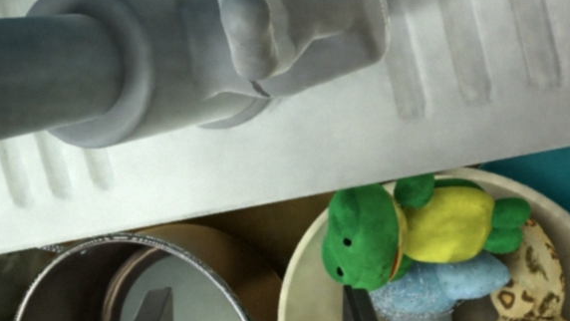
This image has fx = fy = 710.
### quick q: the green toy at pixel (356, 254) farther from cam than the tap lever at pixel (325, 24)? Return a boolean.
true

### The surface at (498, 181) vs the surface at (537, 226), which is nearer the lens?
surface at (498, 181)

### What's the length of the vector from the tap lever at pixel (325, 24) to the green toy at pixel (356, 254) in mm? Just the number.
117

